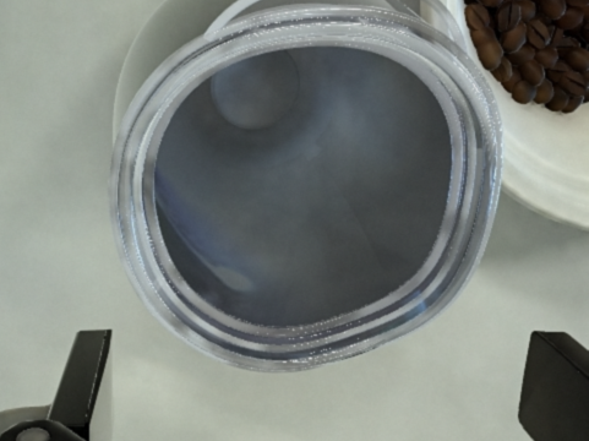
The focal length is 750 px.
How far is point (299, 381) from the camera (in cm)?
31.0
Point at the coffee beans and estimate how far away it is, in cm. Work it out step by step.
Pixel: (501, 38)
Opposite edges: (471, 39), (565, 7)
Span in pixels = sqrt((565 - 471)^2 + (39 - 7)^2) = 99 px
Real span: about 3.0 cm
Distance = focal length * real span / span in pixels = 750 * 3.0 / 99 = 22.7 cm
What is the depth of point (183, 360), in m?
0.30
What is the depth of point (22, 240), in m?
0.28
